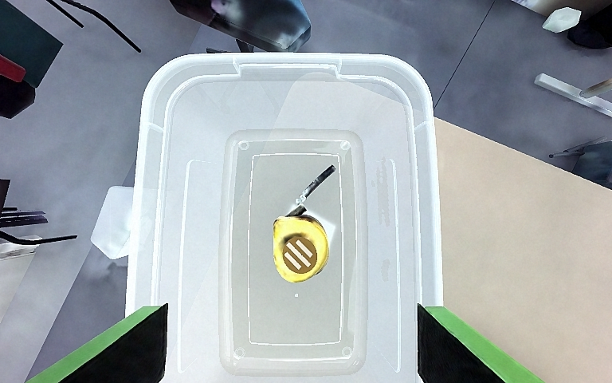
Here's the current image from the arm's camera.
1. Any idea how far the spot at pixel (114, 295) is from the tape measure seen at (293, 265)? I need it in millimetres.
roughly 1530 mm
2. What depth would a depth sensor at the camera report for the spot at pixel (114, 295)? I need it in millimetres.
roughly 1094 mm
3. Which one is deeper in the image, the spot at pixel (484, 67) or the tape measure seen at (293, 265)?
the spot at pixel (484, 67)
